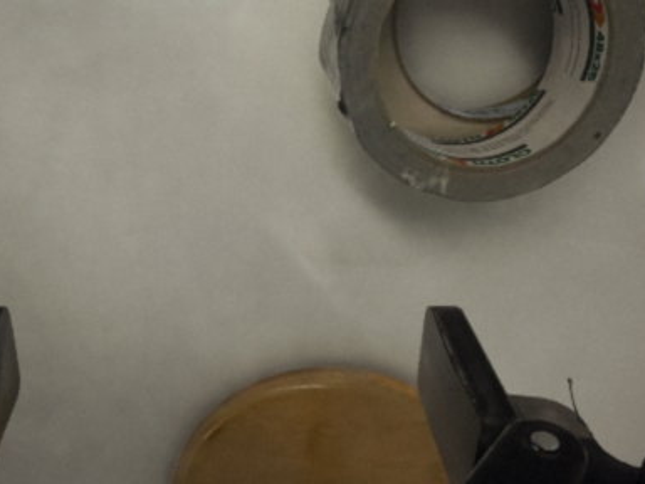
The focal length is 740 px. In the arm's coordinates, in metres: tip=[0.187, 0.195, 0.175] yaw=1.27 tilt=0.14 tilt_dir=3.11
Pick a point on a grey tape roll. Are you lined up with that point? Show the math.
Grey tape roll: at (578, 105)
Where the gripper would land: (239, 147)
Gap right in the image ≈ 0.119 m
Gap up in the image ≈ 0.031 m
Image right, in the arm's axes = (cos(yaw), sin(yaw)) = (cos(1.27), sin(1.27)) = (0.296, 0.955)
Image up, in the arm's axes = (-sin(yaw), cos(yaw)) = (-0.955, 0.296)
Move = gap right * image right + gap up * image up = 0.119 * (0.296, 0.955) + 0.031 * (-0.955, 0.296) = (0.006, 0.123) m
Goal = tip + move = (0.187, 0.195) + (0.006, 0.123) = (0.193, 0.318) m
Distance to move = sqrt(0.006^2 + 0.123^2) = 0.123 m
Lined up (within 0.02 m)? 0.123 >= 0.02, so no
